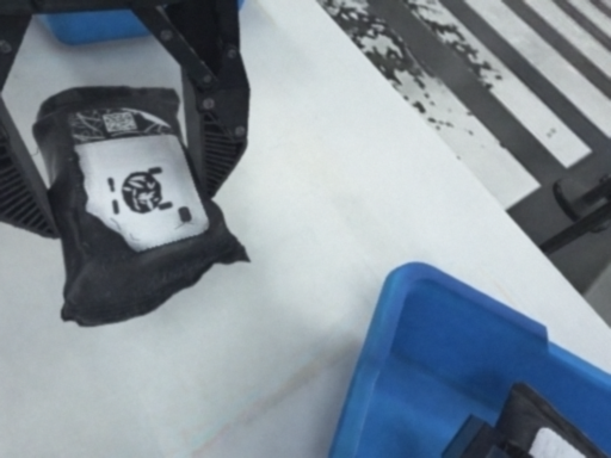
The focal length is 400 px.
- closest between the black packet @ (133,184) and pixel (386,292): The black packet @ (133,184).
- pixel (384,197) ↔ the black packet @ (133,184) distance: 25.6 centimetres.
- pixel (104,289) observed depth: 17.9 centimetres.
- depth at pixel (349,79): 48.5 centimetres.
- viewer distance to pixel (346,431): 19.3 centimetres.
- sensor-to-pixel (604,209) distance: 127.7 centimetres.
